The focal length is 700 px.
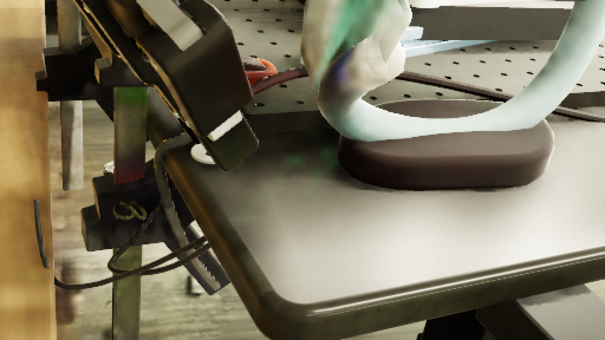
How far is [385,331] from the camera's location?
1.456 m

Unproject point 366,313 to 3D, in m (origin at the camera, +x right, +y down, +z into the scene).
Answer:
(0.026, 0.058, 0.284)

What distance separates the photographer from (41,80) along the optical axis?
0.601 m

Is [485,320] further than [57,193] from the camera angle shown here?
No

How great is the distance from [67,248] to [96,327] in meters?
0.270

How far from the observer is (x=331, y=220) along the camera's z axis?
0.333 m

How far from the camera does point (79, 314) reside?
1375mm

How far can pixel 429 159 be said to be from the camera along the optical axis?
1.180ft

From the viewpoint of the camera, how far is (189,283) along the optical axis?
150.3cm

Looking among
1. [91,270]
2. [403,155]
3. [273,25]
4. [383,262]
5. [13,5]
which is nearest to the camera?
[383,262]

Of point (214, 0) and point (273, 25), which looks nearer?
point (273, 25)

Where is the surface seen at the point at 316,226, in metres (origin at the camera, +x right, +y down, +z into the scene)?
(0.006, 0.026, 0.326)

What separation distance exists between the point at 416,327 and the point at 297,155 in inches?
46.09

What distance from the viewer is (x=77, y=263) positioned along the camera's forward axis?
4.955 ft

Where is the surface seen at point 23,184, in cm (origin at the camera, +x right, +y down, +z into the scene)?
(-18.9, 1.0, 47.3)

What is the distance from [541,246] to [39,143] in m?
0.369

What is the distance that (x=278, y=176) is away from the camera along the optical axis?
363 millimetres

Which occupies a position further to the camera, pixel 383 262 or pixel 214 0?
pixel 214 0

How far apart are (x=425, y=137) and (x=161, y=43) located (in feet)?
0.631

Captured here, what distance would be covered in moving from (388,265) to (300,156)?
0.101 meters

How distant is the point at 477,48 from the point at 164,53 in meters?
0.383

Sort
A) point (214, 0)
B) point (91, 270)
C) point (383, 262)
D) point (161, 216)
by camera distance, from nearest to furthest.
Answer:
point (383, 262), point (161, 216), point (214, 0), point (91, 270)

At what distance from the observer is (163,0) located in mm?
237
